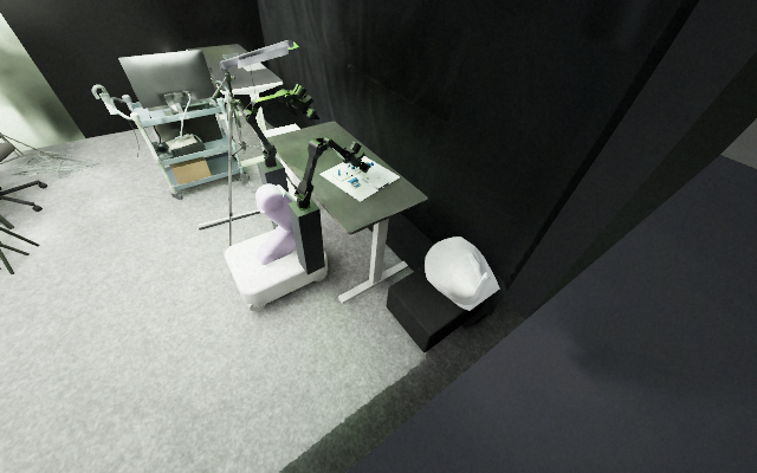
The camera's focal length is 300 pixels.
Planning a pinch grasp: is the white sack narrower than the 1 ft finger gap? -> no
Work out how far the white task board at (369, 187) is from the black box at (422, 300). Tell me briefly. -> ~3 ft
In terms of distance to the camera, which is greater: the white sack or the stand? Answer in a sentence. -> The white sack is further away.
